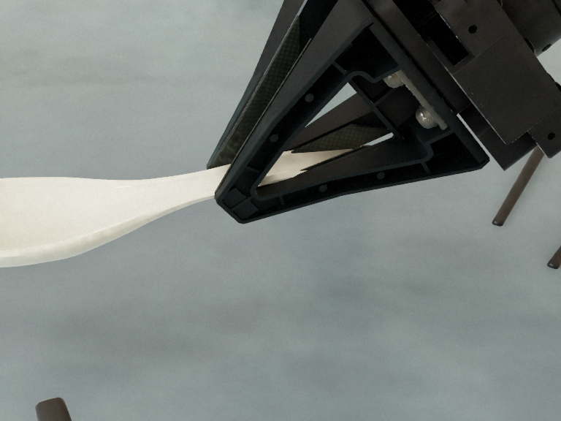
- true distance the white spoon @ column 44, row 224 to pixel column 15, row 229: 9 millimeters
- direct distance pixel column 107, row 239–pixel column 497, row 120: 124 millimeters
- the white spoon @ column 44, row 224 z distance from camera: 337 millimeters
